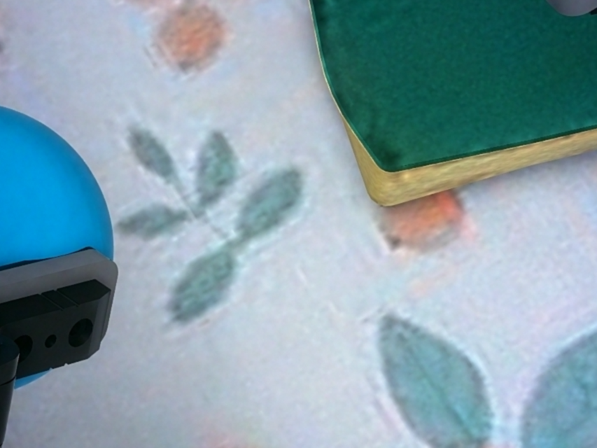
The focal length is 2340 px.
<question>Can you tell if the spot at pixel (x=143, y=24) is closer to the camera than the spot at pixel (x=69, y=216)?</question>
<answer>no</answer>
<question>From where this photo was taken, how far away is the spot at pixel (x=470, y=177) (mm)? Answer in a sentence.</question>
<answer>The depth is 674 mm.</answer>
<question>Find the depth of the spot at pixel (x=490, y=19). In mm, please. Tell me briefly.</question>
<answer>About 662 mm from the camera.</answer>
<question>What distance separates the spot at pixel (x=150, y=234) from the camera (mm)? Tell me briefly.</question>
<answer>Around 679 mm.</answer>
